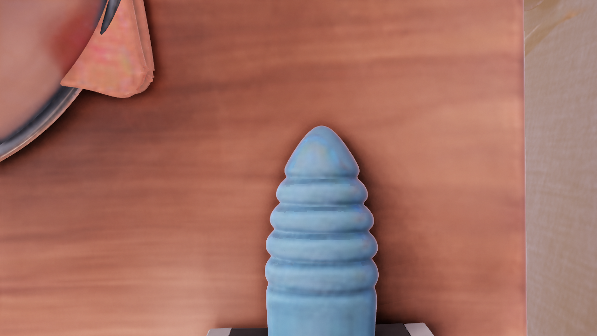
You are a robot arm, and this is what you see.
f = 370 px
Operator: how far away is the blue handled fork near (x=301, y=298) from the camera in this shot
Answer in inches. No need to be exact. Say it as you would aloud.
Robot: three inches
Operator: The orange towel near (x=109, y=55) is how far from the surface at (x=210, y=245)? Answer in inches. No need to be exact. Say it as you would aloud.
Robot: two inches
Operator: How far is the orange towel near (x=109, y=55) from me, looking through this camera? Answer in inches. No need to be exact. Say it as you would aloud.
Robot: three inches
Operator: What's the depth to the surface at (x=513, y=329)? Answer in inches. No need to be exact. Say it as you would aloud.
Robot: three inches
